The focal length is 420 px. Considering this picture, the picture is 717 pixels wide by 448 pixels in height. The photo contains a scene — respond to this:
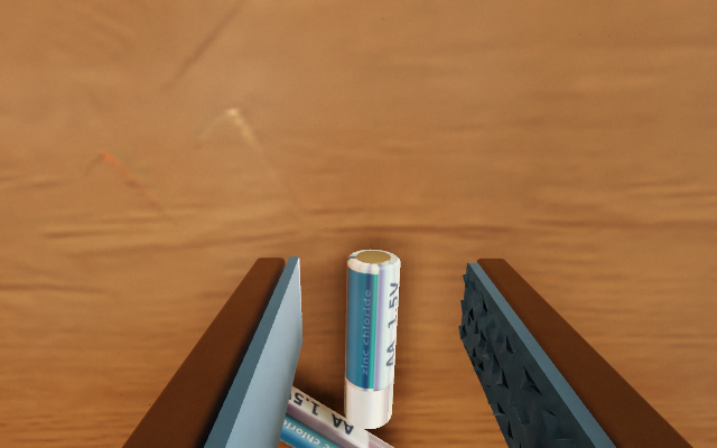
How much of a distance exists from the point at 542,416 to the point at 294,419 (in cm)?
8.4

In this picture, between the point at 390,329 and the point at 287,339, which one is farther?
the point at 390,329

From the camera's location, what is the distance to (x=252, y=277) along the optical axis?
77 mm

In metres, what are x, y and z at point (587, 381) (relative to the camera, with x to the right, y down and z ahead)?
(0.027, 0.018, 0.048)

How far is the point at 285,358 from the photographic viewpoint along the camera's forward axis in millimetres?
70

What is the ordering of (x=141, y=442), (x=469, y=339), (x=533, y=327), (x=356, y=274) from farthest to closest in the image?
(x=356, y=274), (x=469, y=339), (x=533, y=327), (x=141, y=442)

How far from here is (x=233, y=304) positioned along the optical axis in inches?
2.63

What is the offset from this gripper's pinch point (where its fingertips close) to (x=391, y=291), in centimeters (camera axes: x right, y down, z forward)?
(0.4, 0.1, 1.7)

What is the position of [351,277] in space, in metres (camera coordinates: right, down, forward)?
(-0.002, 0.014, 0.107)

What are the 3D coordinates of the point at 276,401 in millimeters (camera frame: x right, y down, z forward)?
(-12, 27, 62)

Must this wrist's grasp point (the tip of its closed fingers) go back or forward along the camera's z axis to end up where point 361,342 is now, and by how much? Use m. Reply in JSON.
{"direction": "forward", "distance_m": 0.020}

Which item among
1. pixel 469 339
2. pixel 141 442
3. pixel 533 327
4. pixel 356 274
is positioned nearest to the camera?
pixel 141 442

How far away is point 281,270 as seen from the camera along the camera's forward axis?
0.08 meters

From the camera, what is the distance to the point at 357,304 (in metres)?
0.11

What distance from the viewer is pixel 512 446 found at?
6.1 centimetres

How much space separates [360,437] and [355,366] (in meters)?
0.03

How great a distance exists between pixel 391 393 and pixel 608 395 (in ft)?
0.26

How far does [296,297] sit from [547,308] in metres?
0.05

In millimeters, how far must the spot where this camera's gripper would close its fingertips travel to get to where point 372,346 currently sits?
25

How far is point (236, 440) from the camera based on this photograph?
4.2 cm

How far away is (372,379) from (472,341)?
0.130 ft

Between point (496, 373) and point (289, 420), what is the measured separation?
0.234 ft

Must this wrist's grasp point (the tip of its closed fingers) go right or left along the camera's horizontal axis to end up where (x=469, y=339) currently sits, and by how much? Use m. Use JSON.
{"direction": "right", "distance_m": 0.018}

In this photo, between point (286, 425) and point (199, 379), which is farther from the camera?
point (286, 425)

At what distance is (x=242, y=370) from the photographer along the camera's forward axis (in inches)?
1.96

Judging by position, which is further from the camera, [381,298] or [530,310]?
[381,298]

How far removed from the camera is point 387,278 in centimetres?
10.5
